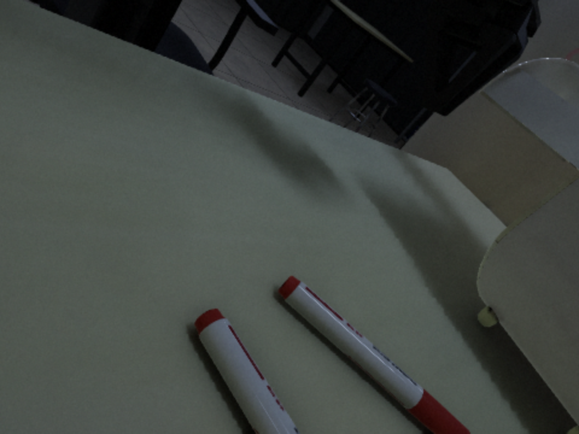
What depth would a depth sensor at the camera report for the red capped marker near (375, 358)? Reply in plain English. About 10.9 inches from the camera.
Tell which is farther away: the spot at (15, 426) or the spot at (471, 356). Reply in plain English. The more distant is the spot at (471, 356).
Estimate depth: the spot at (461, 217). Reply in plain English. I'd say 29.9 inches.
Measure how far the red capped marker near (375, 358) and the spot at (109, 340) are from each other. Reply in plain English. Estimated: 6.1 inches.
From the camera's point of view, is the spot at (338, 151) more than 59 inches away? nope
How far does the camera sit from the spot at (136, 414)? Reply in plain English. That's 6.8 inches.
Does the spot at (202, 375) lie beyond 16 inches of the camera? nope
